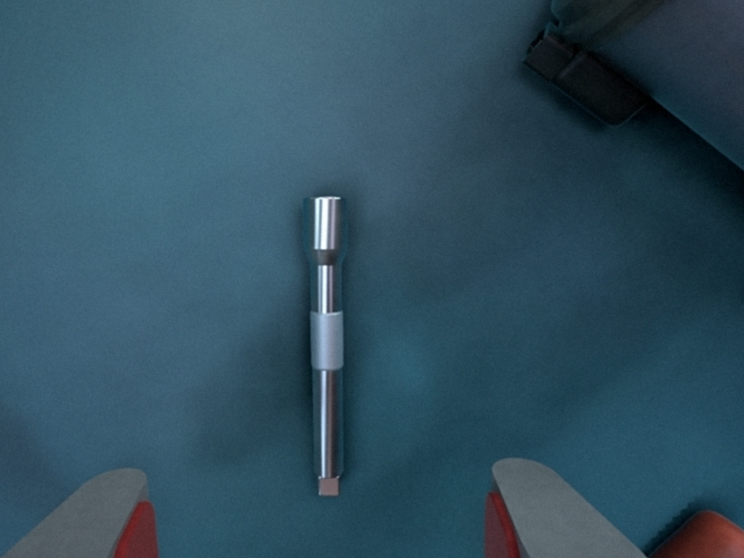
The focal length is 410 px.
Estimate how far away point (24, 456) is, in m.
0.18
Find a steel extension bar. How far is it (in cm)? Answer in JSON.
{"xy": [321, 218], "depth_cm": 15.5}
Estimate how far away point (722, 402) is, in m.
0.18
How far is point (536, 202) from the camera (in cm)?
17.0
